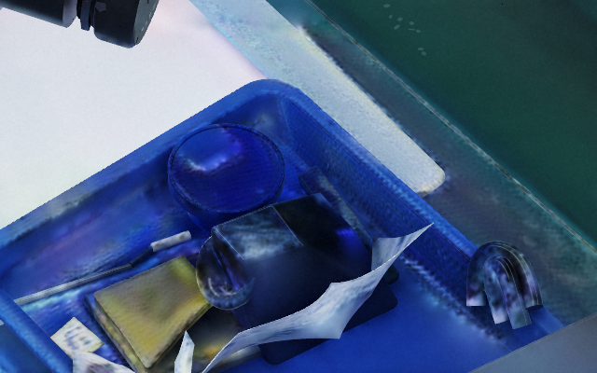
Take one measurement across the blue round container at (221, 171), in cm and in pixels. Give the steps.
Physical span ≈ 6.9 cm
Edges: (171, 194), (277, 147)
Span in the image = √((277 − 171)² + (194 − 147)²) = 116 px
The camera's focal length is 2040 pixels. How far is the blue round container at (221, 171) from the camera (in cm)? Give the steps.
Depth = focal length × physical span / span in the image = 2040 × 6.9 / 116 = 121.3 cm
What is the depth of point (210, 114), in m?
1.211
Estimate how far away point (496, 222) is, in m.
1.204
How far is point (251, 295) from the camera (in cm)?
110.5
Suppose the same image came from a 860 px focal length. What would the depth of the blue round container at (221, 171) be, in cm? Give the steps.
Depth = focal length × physical span / span in the image = 860 × 6.9 / 116 = 51.2 cm
